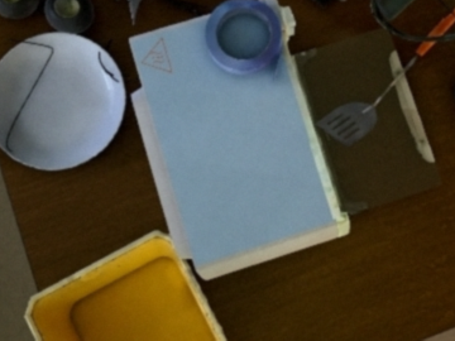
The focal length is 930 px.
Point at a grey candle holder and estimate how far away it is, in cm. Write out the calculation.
Position in the image: (61, 9)
Opposite edges: (44, 10), (93, 10)
Span in the image = 93 − 44 = 49 px
Actual span ≈ 7.7 cm
Distance = focal length × actual span ÷ span in the image = 930 × 7.7 ÷ 49 = 146.1 cm
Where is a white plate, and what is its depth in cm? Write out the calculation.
Position in the image: (49, 110)
Opposite edges: (54, 32), (54, 170)
Span in the image = 170 − 32 = 138 px
Actual span ≈ 22.4 cm
Distance = focal length × actual span ÷ span in the image = 930 × 22.4 ÷ 138 = 151.0 cm
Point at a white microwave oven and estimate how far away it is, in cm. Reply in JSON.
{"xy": [238, 185], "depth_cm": 129.8}
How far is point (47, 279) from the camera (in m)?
1.459
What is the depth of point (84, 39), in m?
1.503
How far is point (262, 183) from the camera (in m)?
1.299
